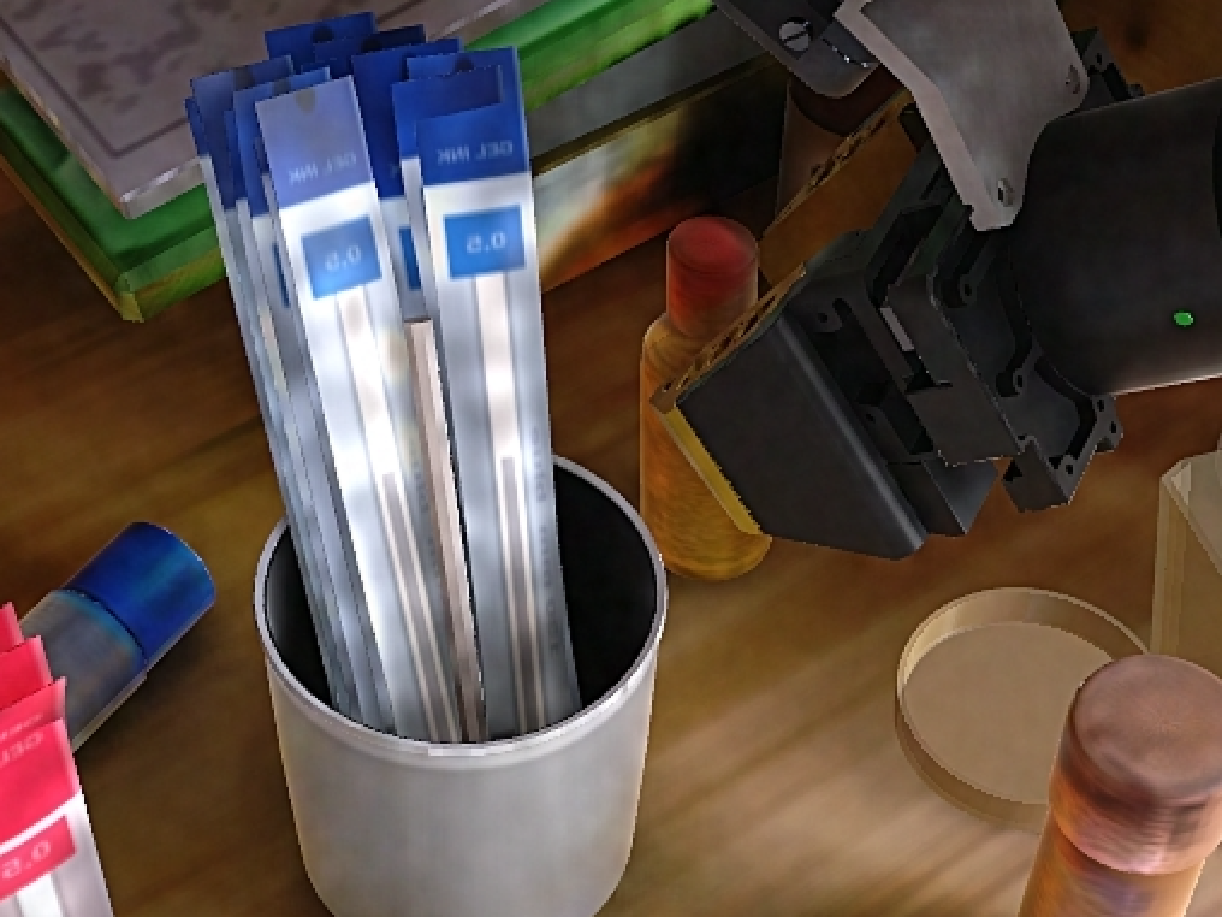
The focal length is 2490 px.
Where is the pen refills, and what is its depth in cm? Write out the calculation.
Pixel: (484, 333)
Opposite edges: (450, 399), (545, 387)
Size in the image = √((545 - 450)² + (399 - 387)²) = 96 px
True size ≈ 1.9 cm
Distance from the camera = focal length · true size / size in the image = 2490 · 1.9 / 96 = 49.3 cm
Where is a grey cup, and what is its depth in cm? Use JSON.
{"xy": [552, 809], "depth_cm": 48.0}
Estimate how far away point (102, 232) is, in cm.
52.4
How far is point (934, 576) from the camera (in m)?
0.604
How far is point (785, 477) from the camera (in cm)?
50.8
